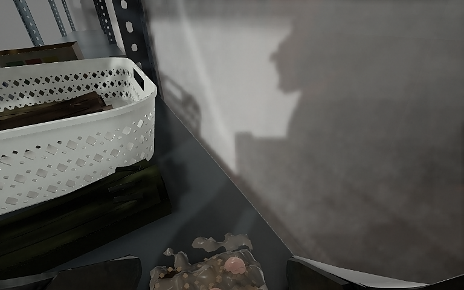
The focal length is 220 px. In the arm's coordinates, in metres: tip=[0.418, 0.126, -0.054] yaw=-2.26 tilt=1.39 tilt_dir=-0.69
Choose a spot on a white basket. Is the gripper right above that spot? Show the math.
White basket: pixel (43, 178)
Where the gripper would land: (212, 265)
Gap right in the image ≈ -0.123 m
Gap up in the image ≈ 0.057 m
Image right, in the arm's axes = (cos(yaw), sin(yaw)) = (cos(-2.26), sin(-2.26)) = (-0.636, -0.772)
Image up, in the arm's axes = (-sin(yaw), cos(yaw)) = (0.772, -0.636)
Move = gap right * image right + gap up * image up = -0.123 * (-0.636, -0.772) + 0.057 * (0.772, -0.636) = (0.122, 0.059) m
Target = tip + move = (0.418, 0.126) + (0.122, 0.059) = (0.540, 0.185) m
Length of the move = sqrt(0.122^2 + 0.059^2) = 0.136 m
Lined up (within 0.02 m)? 0.136 >= 0.02, so no
